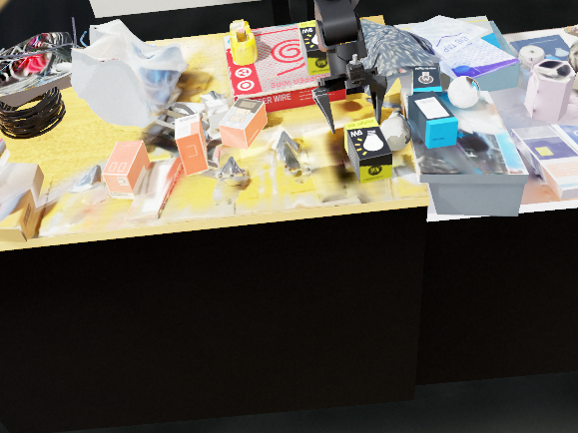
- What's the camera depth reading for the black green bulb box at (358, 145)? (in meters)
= 1.16
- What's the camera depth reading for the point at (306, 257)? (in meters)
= 1.26
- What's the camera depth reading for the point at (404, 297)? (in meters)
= 1.36
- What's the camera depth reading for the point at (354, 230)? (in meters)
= 1.21
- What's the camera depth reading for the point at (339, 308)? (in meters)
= 1.38
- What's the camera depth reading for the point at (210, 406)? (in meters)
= 1.66
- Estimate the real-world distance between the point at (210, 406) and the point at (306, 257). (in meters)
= 0.60
